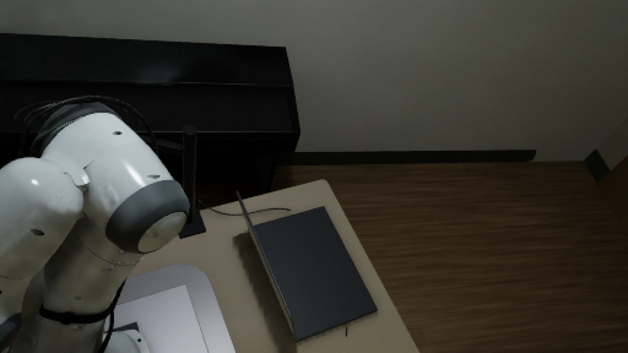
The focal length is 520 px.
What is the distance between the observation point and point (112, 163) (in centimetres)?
60.4

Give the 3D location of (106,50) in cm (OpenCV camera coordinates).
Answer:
(-73.2, -44.3, 184.0)

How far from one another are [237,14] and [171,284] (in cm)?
107.4

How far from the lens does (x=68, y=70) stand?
1.750m

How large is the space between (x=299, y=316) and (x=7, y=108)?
1150mm

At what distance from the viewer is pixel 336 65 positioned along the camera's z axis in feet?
7.228

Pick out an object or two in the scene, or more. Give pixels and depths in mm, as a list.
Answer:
- laptop computer (304, 294): 1307 mm

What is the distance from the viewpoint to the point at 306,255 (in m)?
1.374

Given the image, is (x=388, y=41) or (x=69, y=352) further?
(x=388, y=41)

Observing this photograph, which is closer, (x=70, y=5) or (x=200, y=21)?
(x=70, y=5)

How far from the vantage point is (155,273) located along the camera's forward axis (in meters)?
1.269

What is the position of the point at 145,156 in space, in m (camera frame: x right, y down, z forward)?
(-0.203, -0.024, 0.630)

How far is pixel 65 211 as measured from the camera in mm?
561

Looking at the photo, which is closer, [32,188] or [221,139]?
[32,188]

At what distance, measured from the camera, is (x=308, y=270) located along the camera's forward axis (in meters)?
1.350

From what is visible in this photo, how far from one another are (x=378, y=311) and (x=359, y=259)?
0.152m

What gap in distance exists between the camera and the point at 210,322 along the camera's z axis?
4.017ft

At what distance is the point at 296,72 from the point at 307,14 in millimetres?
296
